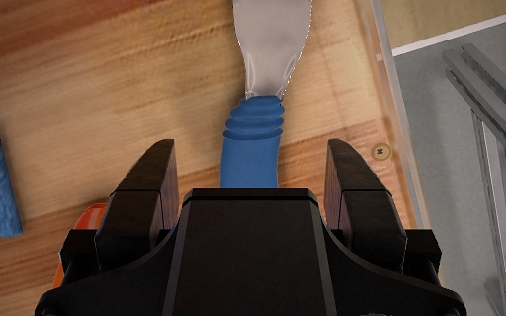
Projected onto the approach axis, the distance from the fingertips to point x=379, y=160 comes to 2 centimeters.
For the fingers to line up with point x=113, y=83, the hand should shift 5 centimeters left.
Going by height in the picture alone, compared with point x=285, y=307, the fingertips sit higher.
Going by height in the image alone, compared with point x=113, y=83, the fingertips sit lower.
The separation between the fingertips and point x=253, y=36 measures 5 centimeters.
